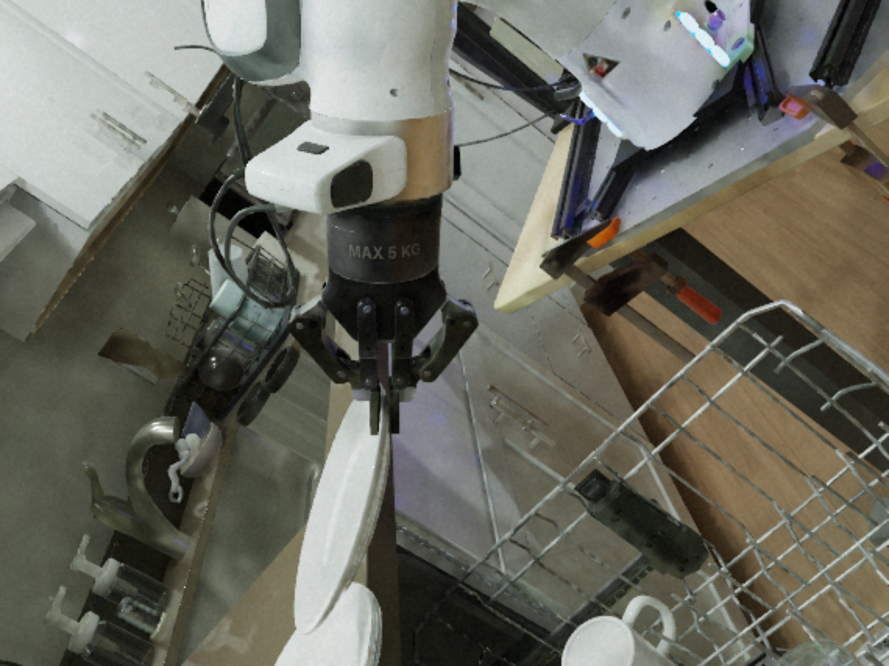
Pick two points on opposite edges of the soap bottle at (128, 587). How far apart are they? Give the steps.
Real size ≈ 16.3 cm
Opposite edges: (76, 554), (162, 609)
Size in pixels = √((162 − 76)² + (609 − 554)²) = 102 px
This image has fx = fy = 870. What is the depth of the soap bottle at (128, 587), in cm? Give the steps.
Distance from the camera = focal length × real size ÷ size in pixels = 870 × 16.3 ÷ 102 = 139.0 cm
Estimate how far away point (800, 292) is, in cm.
199.7
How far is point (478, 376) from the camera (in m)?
1.52
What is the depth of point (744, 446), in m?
1.87
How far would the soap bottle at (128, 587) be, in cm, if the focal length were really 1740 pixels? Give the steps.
Distance from the camera = focal length × real size ÷ size in pixels = 1740 × 16.3 ÷ 102 = 278.1 cm
